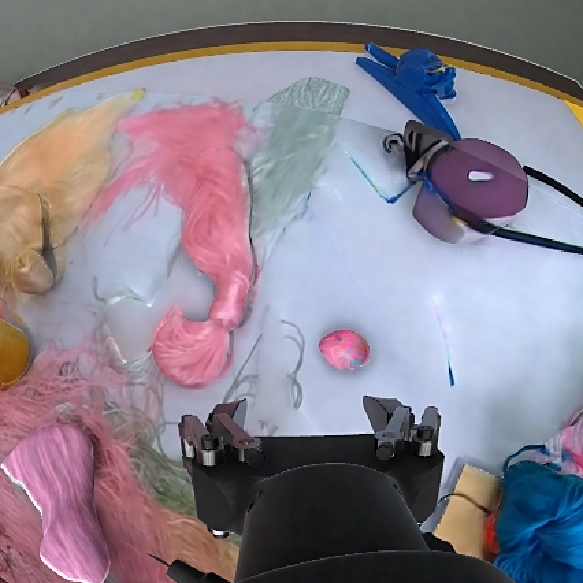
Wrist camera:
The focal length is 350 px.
1. Estimate the camera's range to the beige loose threads @ (63,156). Use millimetres. Format: JSON
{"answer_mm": 485}
2. distance from camera to the spot at (241,48), in millimetres? Format: JSON
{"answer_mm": 654}
3. What distance is the spot at (259,545) from the camera at, in millimetres? Format: JSON
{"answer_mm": 58}
4. how far away is the spot at (476,537) from the beige loose threads @ (63,156)
Use millimetres. Format: JSON
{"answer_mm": 799}
